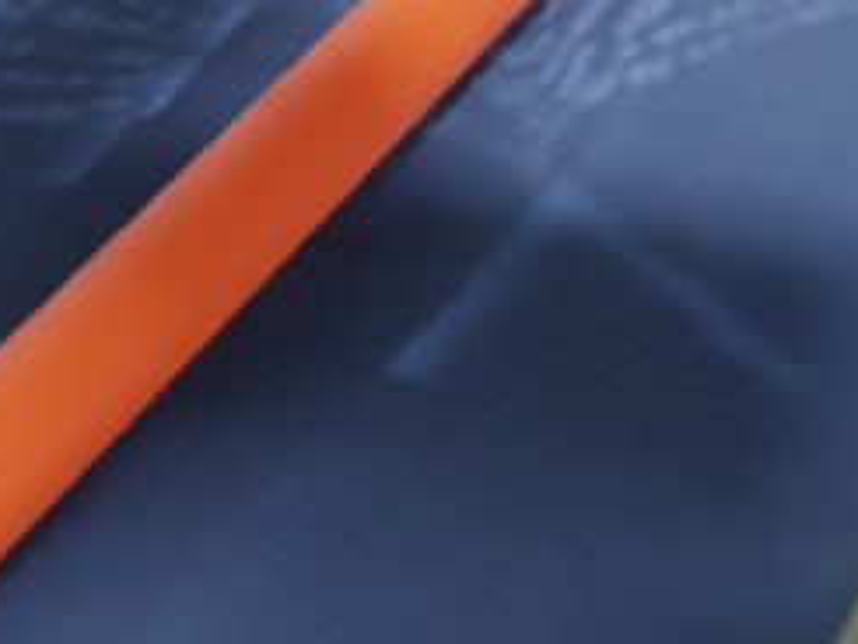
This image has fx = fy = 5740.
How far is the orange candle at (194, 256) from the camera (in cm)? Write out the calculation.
True span ~ 1.1 cm
Opposite edges: (143, 206), (241, 303)
Apparent span = sqrt((241 - 143)**2 + (303 - 206)**2) = 138 px
Distance = focal length * true span / apparent span = 5740 * 1.1 / 138 = 45.8 cm
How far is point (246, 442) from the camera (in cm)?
45.5
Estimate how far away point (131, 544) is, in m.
0.440
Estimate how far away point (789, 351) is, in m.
0.474
